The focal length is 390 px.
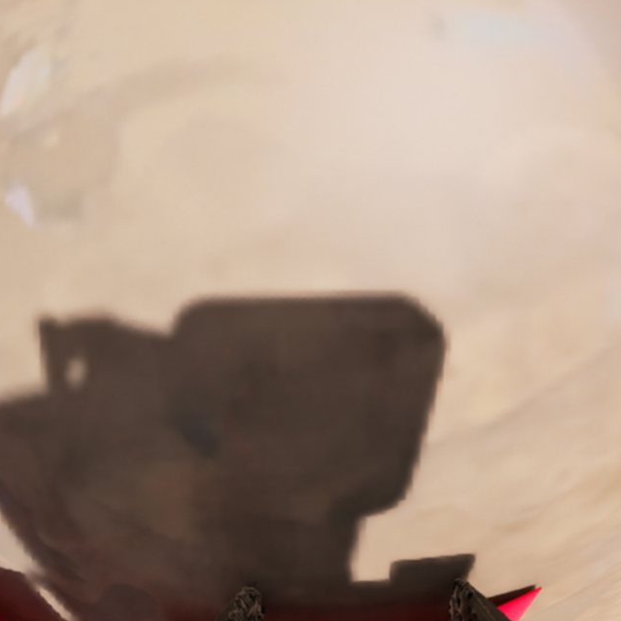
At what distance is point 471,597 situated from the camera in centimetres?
6.7

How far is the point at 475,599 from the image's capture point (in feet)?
0.22

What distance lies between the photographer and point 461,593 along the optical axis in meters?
0.07

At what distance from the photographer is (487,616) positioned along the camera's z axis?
58mm

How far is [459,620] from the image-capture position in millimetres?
67

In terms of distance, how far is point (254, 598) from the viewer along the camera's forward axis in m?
0.07

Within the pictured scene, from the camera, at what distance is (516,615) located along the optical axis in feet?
0.26

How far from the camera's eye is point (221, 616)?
6.4 cm

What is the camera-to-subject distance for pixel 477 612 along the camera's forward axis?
0.06 metres
